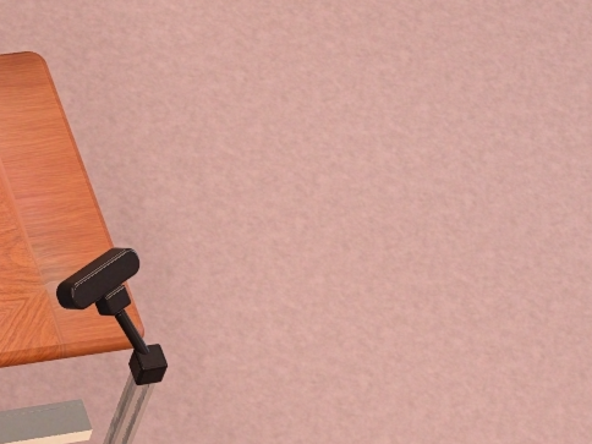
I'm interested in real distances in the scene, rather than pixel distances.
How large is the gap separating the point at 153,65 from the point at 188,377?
535mm

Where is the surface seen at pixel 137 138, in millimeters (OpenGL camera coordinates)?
(-224, 118, -4321)

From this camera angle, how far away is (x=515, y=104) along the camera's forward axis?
4.541m

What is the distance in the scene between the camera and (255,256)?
4251 mm

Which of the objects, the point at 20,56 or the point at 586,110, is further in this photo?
the point at 586,110

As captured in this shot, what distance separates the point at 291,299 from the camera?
422.3 centimetres

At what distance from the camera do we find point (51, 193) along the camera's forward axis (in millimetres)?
3427

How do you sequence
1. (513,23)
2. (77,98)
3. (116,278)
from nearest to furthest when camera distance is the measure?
1. (116,278)
2. (77,98)
3. (513,23)

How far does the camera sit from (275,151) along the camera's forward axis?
4.372 meters

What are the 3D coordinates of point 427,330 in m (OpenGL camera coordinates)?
(0.183, -0.151, -4.250)

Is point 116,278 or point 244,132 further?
point 244,132

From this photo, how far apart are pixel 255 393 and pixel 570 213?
610 mm

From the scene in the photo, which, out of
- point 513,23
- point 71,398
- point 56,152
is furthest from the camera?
point 513,23

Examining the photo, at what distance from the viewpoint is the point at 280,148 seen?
4.377 meters

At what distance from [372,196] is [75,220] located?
1.020 metres

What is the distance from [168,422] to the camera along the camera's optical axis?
4051 millimetres

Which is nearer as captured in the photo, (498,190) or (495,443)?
(495,443)

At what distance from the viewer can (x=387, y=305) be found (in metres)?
4.259

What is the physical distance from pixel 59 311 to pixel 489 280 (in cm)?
113.0

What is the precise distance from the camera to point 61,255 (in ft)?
11.091

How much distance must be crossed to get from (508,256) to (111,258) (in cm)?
153.2

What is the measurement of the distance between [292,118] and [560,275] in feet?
1.466

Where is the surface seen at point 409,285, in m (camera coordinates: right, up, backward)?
(0.159, -0.089, -4.289)
